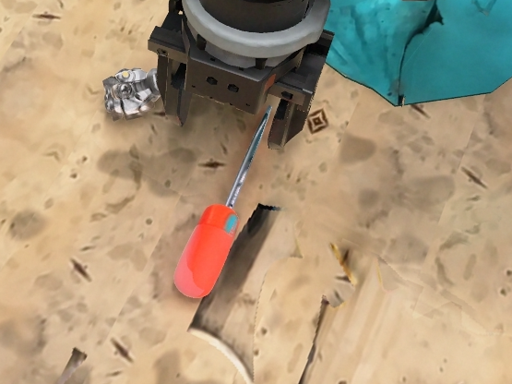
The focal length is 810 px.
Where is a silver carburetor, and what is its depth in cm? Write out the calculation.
Position in the image: (125, 101)
Endpoints: (129, 69), (133, 119)
Span in pixels = sqrt((133 - 129)^2 + (119 - 69)^2) = 50 px
Real span: about 3.1 cm
Depth = focal length * real span / span in pixels = 810 * 3.1 / 50 = 50.2 cm
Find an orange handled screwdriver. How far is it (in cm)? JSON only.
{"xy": [221, 230], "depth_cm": 44.6}
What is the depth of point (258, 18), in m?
0.327
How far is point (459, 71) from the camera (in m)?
0.520
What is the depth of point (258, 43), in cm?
33.3
